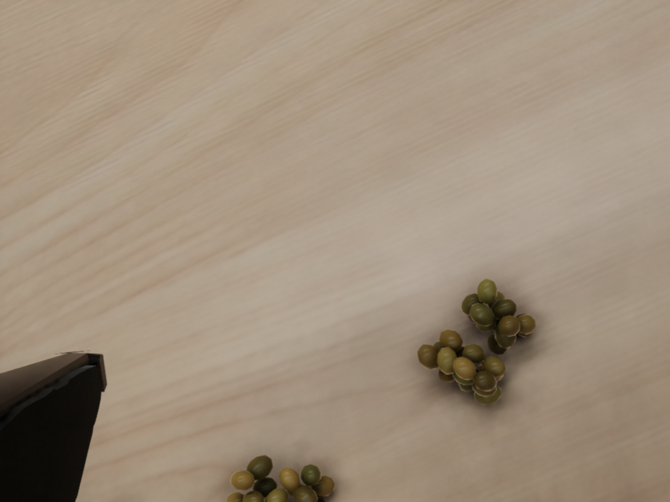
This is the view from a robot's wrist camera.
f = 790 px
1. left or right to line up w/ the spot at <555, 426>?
right
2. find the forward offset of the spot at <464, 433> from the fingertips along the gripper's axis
3.4 cm
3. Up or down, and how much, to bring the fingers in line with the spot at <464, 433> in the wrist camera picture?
down: 3.7 cm
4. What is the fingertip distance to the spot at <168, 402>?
8.3 cm
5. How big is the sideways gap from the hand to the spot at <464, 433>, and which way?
right: 1.3 cm
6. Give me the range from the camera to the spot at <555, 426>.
15.0 cm
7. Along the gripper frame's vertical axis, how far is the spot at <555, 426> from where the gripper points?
down: 3.4 cm
